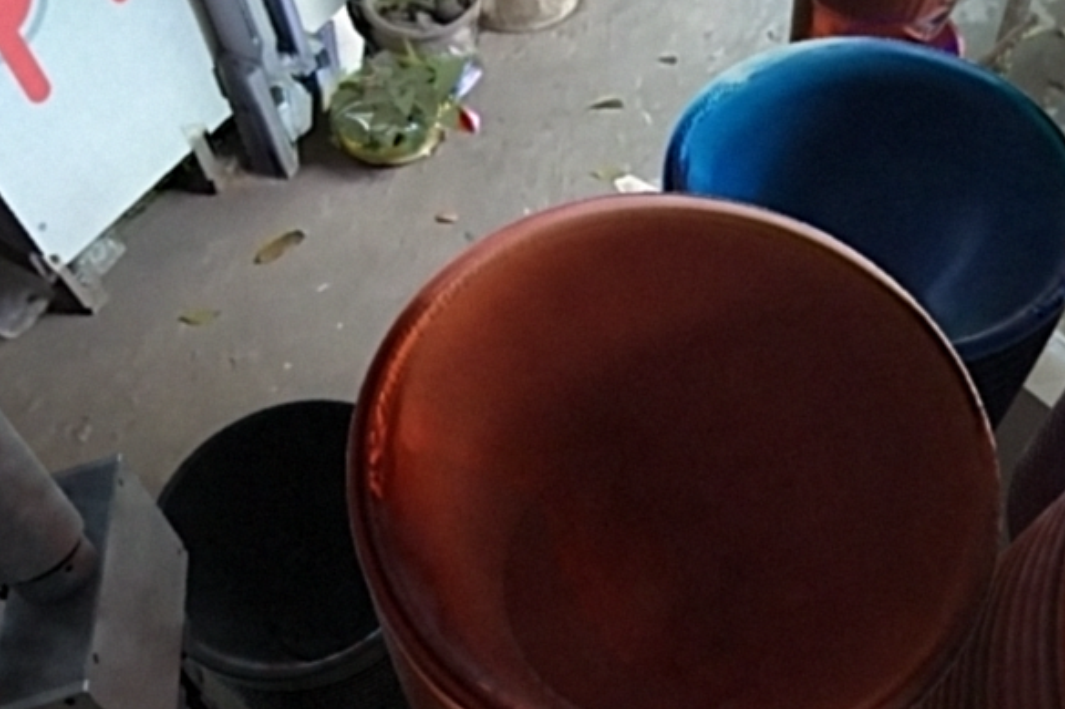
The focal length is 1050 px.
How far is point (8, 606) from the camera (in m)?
0.477
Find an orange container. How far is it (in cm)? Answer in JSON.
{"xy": [553, 516], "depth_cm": 65.6}
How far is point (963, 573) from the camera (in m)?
0.468
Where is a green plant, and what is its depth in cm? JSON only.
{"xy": [394, 115], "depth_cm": 198.7}
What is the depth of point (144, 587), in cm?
52.6
